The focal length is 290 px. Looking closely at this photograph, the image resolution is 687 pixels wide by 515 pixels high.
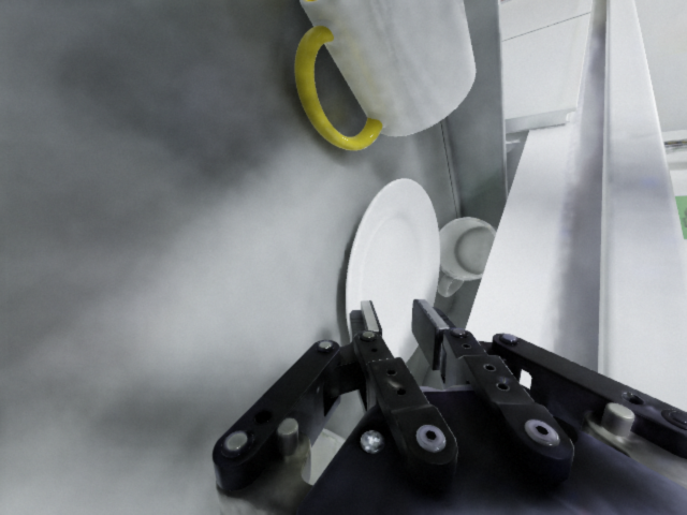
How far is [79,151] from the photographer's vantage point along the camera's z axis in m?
0.10

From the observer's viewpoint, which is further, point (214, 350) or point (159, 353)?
point (214, 350)

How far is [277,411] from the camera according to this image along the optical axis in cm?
8.2

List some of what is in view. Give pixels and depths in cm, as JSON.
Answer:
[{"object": "white mug", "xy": [400, 54], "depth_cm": 15.9}]

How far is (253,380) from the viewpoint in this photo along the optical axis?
0.17 m

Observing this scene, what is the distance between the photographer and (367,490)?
0.06 metres

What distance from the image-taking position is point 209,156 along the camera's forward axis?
13.9 cm

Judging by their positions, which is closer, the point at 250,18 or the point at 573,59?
the point at 250,18

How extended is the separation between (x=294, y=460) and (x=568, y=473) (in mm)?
63

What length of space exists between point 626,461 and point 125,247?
0.17 m

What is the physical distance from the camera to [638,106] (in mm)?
282

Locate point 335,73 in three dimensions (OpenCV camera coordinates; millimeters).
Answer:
(-6, -131, 203)

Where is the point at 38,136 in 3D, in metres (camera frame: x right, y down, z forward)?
(-0.101, -0.040, 0.094)

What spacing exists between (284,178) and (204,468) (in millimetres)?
168

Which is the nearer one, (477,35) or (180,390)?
(180,390)

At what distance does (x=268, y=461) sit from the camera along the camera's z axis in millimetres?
75

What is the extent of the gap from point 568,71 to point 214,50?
1.647 ft

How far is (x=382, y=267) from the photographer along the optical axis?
0.27 meters
